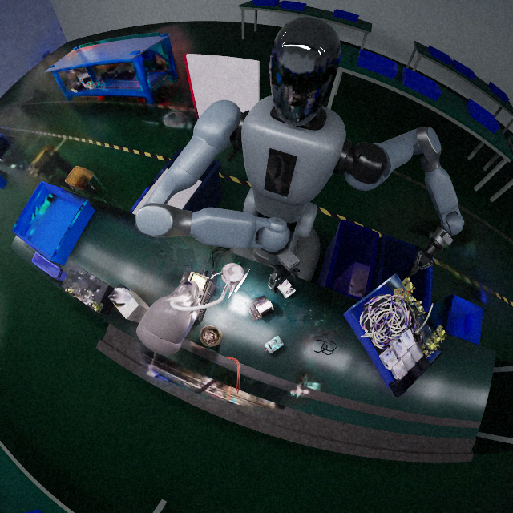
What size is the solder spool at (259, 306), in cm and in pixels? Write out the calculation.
Physical span: about 8.1 cm
Edges: (256, 298), (264, 317)
Span in the image = sqrt((264 - 256)^2 + (317 - 298)^2) = 21 px
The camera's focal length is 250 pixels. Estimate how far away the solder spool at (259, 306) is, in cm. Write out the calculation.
Depth = focal length * physical span / span in the image = 250 * 8.1 / 21 = 96.4 cm
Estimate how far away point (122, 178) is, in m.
2.081
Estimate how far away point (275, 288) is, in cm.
90.3
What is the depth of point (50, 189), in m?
1.123
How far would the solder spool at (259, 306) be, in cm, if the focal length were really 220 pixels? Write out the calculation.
Depth = focal length * physical span / span in the image = 220 * 8.1 / 21 = 84.9 cm
